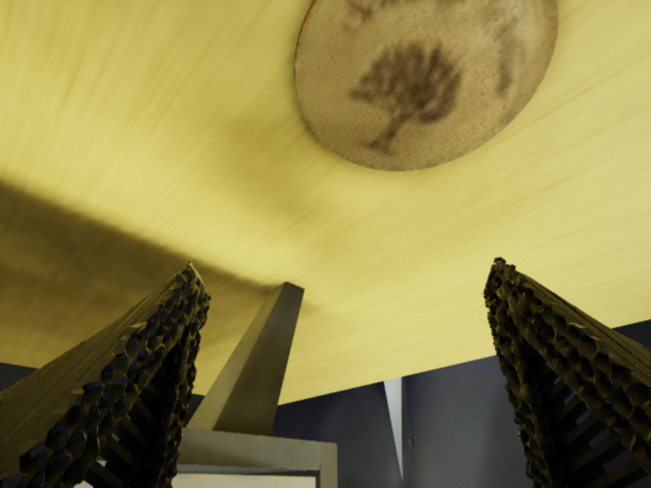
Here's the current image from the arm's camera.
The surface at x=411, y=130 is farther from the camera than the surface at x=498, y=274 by 63 mm.
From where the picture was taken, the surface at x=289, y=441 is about 224 mm away.
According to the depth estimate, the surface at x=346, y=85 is 149 mm from the camera.
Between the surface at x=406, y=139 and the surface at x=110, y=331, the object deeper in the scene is the surface at x=406, y=139.
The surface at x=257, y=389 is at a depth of 253 mm.
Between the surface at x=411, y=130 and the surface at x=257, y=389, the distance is 198 mm.
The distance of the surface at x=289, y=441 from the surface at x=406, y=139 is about 192 mm.
